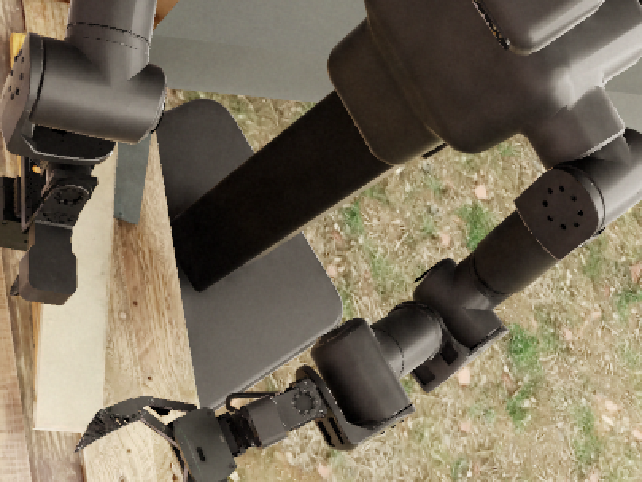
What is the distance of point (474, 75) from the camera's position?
47.66 inches

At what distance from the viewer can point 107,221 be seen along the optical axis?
1348 mm

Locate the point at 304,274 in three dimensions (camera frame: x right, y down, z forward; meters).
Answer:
(-0.035, 0.073, 2.340)

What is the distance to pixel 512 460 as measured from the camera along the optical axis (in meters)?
2.908

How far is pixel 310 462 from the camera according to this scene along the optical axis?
256.2cm

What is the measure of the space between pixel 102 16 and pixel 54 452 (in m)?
0.555

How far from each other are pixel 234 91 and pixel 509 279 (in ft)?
5.283

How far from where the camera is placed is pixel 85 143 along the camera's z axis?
1.029 m

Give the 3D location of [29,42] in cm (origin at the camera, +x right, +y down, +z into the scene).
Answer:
(-24.6, -16.7, 94.3)

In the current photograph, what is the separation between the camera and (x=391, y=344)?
125.6cm

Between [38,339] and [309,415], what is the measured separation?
13.27 inches

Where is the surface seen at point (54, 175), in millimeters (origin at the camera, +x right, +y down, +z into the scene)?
(-244, -59, 1016)

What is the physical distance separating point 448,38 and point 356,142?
49.4 centimetres

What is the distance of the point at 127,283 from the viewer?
1405 millimetres

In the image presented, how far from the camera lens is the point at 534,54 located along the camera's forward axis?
115.1cm

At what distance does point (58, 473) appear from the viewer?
1.273 meters
